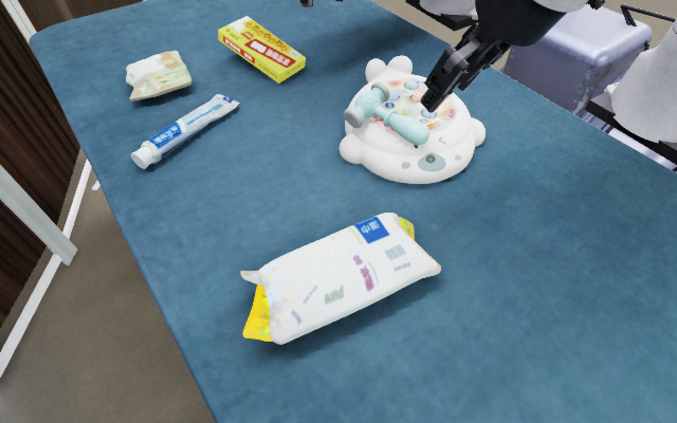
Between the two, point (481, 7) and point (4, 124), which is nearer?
point (481, 7)

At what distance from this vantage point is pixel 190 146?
0.646 m

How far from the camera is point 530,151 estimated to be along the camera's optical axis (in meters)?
0.635

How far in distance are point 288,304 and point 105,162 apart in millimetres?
406

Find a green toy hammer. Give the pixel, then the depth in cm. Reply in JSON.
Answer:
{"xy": [364, 103], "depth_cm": 58.2}

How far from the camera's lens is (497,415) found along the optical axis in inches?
15.61

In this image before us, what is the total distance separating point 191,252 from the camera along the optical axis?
20.41 inches

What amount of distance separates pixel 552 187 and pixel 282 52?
1.722 feet

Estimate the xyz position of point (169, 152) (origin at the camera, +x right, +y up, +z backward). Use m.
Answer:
(-0.266, 0.093, -0.637)

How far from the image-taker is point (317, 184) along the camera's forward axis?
1.943 feet

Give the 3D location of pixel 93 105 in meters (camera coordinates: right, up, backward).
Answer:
(-0.435, 0.189, -0.715)

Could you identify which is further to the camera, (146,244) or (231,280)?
(146,244)

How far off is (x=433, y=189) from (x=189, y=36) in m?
0.639

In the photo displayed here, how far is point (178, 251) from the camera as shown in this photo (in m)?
0.520

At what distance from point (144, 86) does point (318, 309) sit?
1.740 ft

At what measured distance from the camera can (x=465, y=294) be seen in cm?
47.9

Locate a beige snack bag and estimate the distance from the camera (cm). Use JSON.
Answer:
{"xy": [142, 79], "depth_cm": 71.2}

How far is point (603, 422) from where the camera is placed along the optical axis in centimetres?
39.2

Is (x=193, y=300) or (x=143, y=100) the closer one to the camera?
(x=193, y=300)
